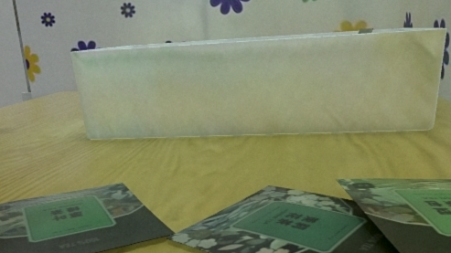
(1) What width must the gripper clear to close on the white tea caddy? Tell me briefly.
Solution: About 8.1 cm, judging by the image.
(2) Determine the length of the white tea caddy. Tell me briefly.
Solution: Roughly 29.9 cm.
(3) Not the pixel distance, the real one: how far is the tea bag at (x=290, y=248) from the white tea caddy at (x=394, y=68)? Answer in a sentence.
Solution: The distance is about 23.2 cm.
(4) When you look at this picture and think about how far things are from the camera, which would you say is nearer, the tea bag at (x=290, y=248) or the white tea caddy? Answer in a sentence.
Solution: The tea bag is closer.
